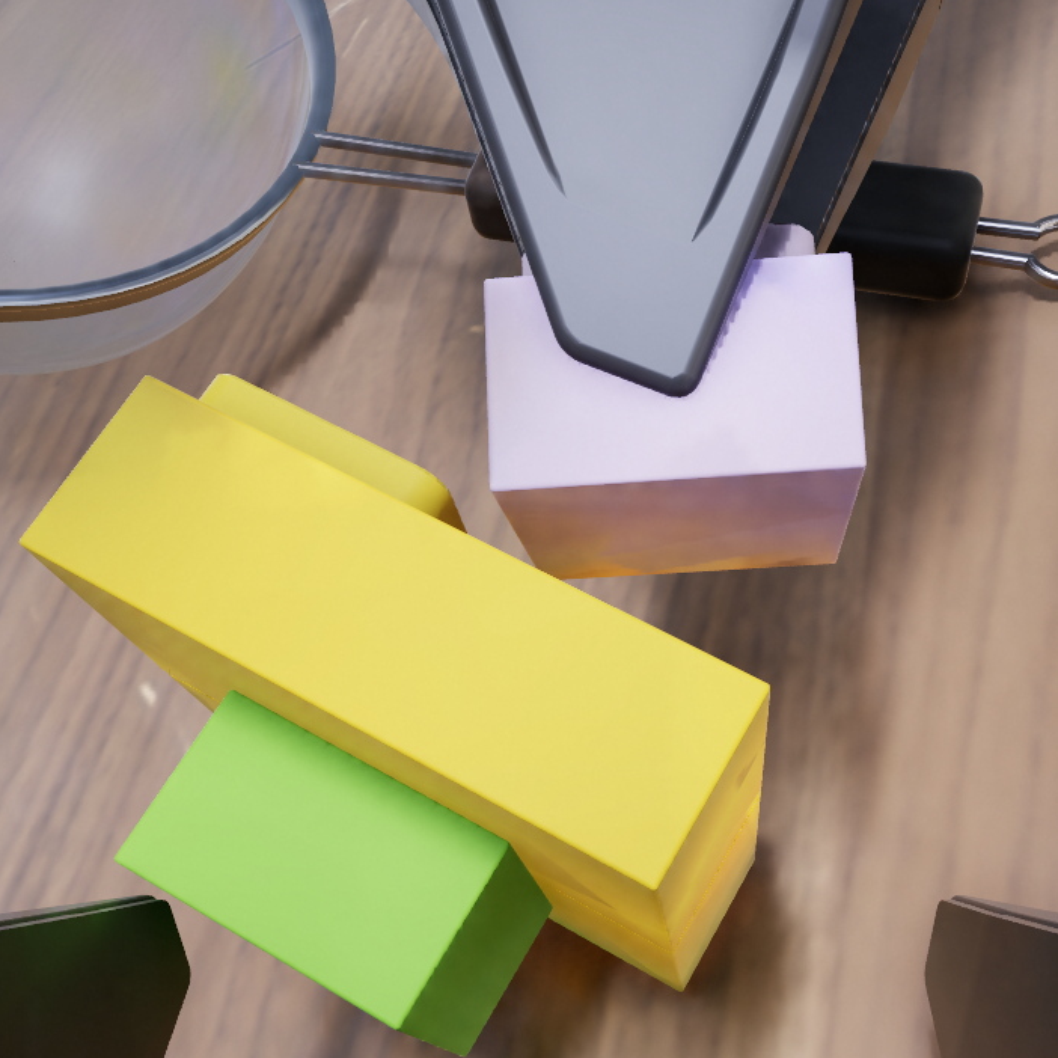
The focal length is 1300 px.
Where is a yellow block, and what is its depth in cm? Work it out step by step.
Position in the image: (229, 526)
Opposite edges: (32, 522), (714, 932)
Size in the image = √((714 - 32)² + (932 - 522)²) = 796 px
Actual size ≈ 7.5 cm
Distance = focal length × actual size / size in the image = 1300 × 7.5 / 796 = 12.2 cm
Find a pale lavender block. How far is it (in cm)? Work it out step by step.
Position in the image: (594, 469)
Opposite edges: (488, 412), (860, 390)
Size in the image = √((860 - 488)² + (412 - 390)²) = 373 px
Actual size ≈ 3.2 cm
Distance = focal length × actual size / size in the image = 1300 × 3.2 / 373 = 11.2 cm
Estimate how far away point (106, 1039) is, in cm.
11.3
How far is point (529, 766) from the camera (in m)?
0.104
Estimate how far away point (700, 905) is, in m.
0.132
